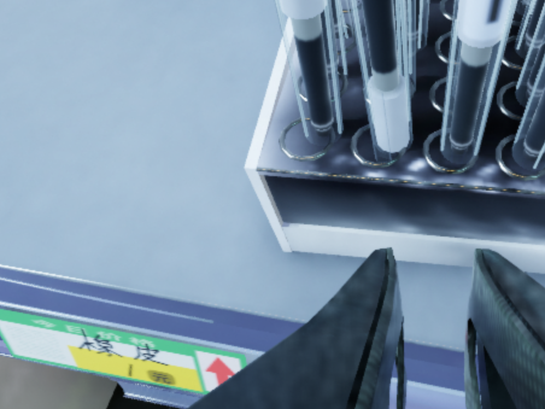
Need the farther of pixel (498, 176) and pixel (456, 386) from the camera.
pixel (456, 386)
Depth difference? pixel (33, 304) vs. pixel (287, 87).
around 6.0 cm
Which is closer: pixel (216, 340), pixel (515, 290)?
pixel (515, 290)
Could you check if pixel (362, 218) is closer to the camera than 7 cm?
no
